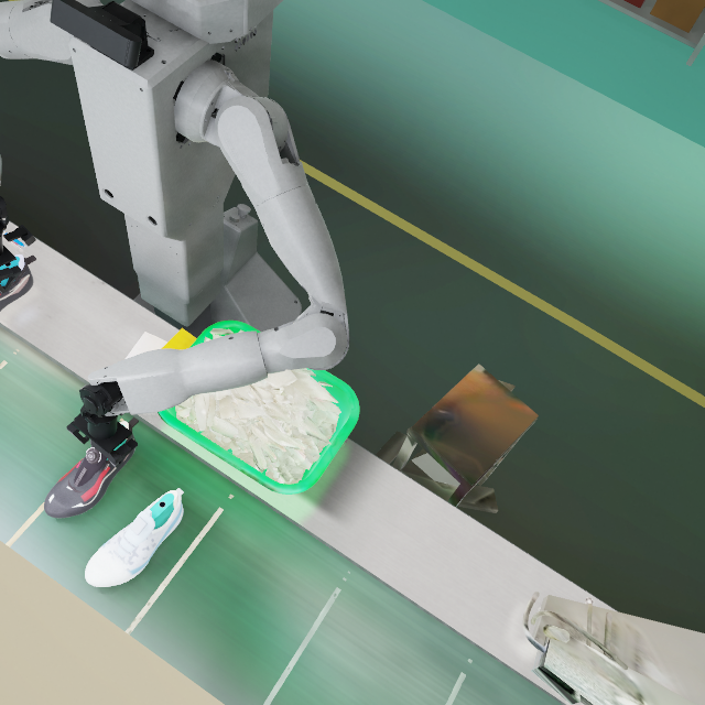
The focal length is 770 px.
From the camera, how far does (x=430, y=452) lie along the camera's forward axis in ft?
6.94

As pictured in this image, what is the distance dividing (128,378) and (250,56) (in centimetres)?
70.2

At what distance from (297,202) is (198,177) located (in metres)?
0.33

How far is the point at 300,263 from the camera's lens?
1460 mm

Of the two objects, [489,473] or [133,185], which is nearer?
[133,185]

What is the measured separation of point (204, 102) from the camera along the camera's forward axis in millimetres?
1425

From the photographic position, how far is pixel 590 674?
153.9 centimetres

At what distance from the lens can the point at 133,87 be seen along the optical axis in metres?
1.35

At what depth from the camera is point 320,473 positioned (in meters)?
1.64

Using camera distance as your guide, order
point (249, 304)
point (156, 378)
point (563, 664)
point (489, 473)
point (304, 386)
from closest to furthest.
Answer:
point (156, 378)
point (563, 664)
point (304, 386)
point (249, 304)
point (489, 473)

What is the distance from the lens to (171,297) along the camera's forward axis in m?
2.03

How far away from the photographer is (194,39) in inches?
55.04

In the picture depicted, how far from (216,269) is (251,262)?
33.0 cm

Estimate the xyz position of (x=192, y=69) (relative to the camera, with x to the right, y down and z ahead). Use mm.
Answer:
(-295, -520, 1414)

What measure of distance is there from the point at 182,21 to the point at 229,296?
3.316 ft

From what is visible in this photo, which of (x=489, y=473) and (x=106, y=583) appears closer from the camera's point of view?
(x=106, y=583)

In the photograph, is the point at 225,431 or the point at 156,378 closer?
the point at 156,378

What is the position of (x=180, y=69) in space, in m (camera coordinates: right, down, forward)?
(-0.310, -0.507, 1.380)

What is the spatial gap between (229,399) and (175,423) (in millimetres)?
127

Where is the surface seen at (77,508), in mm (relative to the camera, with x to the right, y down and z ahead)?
(-578, 328, 1617)

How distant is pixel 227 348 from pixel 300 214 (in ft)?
0.95

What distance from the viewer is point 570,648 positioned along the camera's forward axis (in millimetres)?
1560

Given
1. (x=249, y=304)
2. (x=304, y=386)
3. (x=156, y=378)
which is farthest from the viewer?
(x=249, y=304)
